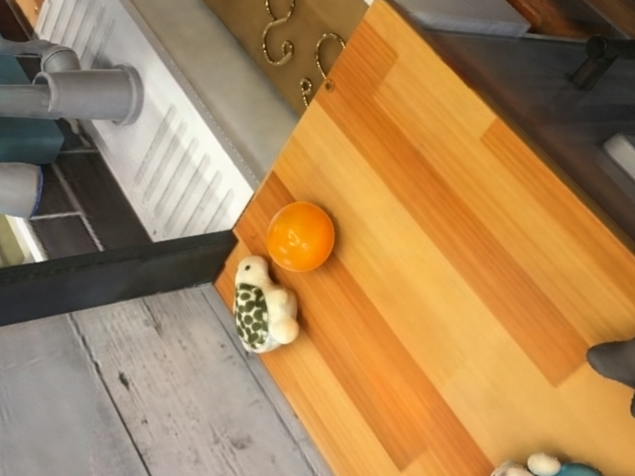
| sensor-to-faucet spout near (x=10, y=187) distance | 0.491 m. |
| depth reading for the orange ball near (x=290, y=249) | 0.474 m. |
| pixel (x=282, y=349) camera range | 0.548 m. |
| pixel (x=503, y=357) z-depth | 0.428 m. |
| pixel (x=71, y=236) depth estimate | 0.599 m. |
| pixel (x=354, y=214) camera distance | 0.489 m. |
